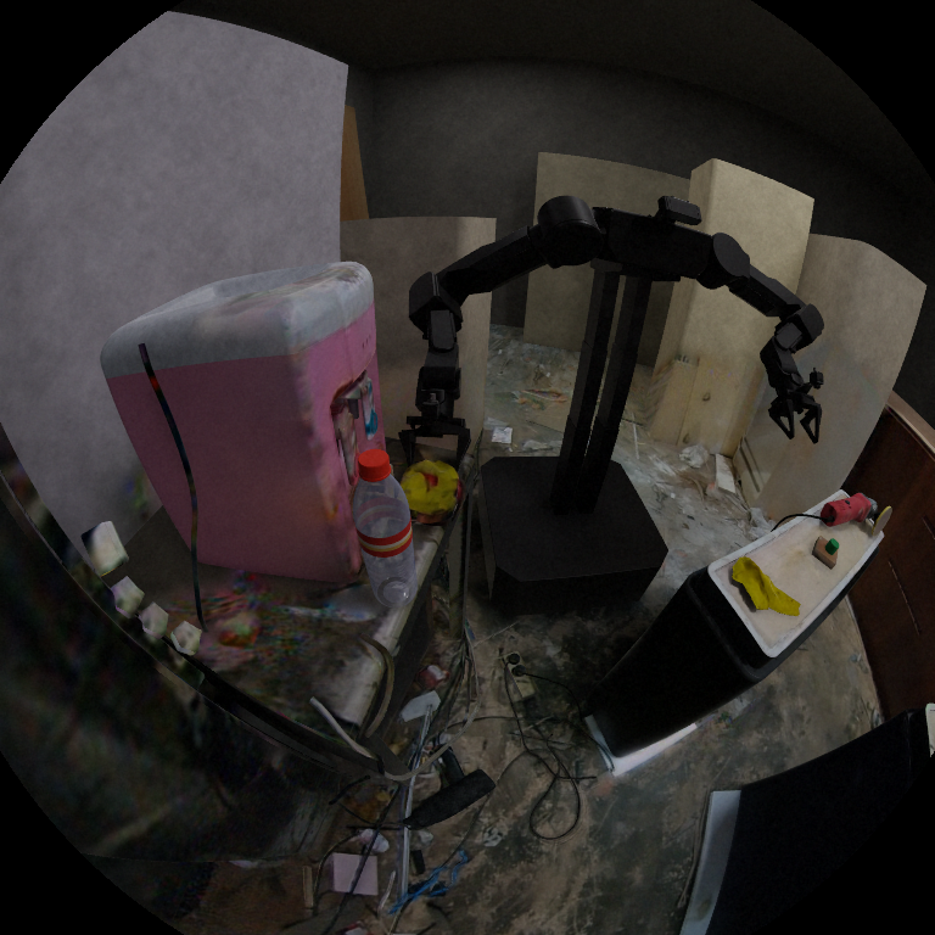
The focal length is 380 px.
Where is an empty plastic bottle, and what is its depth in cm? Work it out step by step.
Location: (391, 558)
Edges: (360, 546), (412, 537)
Span in the image = √((412 - 360)² + (546 - 537)²) = 53 px
Real span ≈ 5.8 cm
Distance = focal length × real span / span in the image = 380 × 5.8 / 53 = 41.6 cm
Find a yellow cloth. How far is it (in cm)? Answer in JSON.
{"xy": [763, 592], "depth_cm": 48.8}
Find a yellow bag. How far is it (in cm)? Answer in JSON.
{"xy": [431, 503], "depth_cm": 57.4}
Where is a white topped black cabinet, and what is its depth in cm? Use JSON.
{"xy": [684, 639], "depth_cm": 57.3}
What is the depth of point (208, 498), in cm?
39.3
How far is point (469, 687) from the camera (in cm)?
89.6
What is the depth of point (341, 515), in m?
0.42
